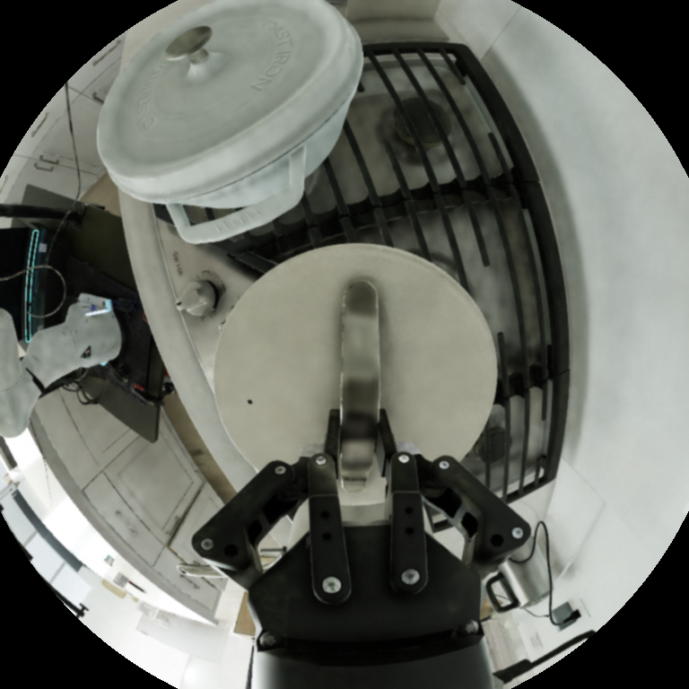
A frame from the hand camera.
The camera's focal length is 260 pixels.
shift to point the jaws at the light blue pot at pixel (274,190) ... left by 0.071 m; up by 0.150 m
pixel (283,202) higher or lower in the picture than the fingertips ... higher
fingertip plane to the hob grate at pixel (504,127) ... 0.179 m
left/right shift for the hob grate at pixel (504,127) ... right by 0.194 m
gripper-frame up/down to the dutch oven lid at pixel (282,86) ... up by 0.218 m
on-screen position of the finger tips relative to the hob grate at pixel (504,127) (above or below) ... below
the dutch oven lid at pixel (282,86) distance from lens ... 0.112 m
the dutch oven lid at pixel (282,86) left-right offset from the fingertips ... left by 0.049 m
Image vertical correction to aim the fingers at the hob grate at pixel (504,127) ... up
